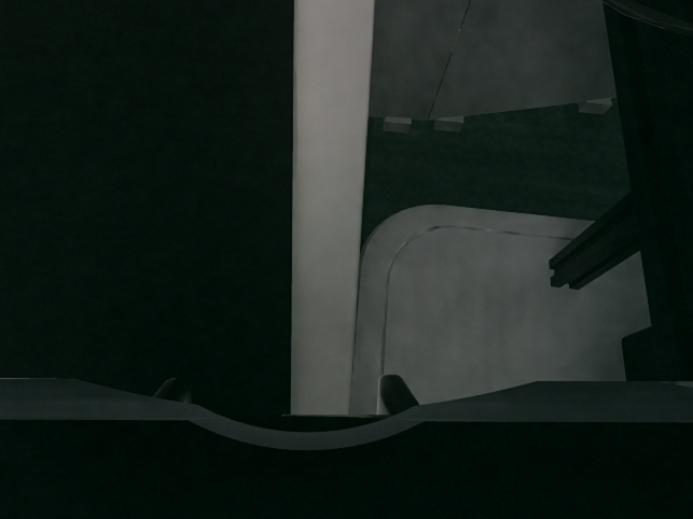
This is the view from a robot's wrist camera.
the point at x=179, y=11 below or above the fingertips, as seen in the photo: Above.
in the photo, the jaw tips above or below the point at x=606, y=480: Above.
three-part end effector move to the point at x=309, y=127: 0.6 centimetres to the right / 5.1 centimetres up / 7.9 centimetres forward.
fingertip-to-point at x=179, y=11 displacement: 4.3 centimetres to the left / 8.8 centimetres up / 11.4 centimetres forward.
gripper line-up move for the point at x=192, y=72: 3.6 centimetres to the left / 6.8 centimetres up.
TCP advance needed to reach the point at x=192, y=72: 9.4 centimetres.
